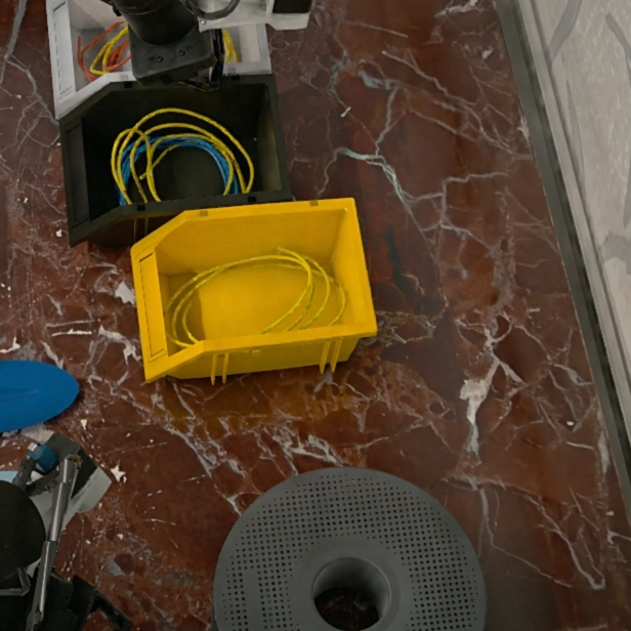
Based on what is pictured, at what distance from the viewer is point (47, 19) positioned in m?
1.655

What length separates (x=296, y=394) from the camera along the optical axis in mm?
1551

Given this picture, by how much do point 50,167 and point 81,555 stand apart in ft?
1.128

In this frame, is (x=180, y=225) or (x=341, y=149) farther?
(x=341, y=149)

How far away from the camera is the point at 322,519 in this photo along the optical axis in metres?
1.505

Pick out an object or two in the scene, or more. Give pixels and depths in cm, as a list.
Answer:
- blue trowel [15,405]: 152.1 cm
- yellow cable [120,180]: 156.6 cm
- grey round spool [404,557]: 142.5 cm
- blue cable [225,164]: 161.4 cm

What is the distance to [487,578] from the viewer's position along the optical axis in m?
1.495

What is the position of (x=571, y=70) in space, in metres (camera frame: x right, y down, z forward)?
(0.222, -0.213, 1.690)

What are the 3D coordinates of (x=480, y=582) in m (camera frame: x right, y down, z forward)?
(0.121, 0.195, 1.422)

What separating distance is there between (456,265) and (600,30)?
8.99 inches

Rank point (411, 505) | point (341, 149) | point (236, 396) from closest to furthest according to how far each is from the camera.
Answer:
point (411, 505), point (236, 396), point (341, 149)

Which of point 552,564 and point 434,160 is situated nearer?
point 552,564

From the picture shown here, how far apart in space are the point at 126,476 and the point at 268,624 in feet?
0.614

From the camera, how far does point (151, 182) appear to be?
1.586m

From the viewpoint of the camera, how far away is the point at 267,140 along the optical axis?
1.596 meters

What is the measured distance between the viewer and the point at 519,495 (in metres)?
1.527

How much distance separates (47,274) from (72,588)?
37.6cm

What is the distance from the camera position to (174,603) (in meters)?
1.466
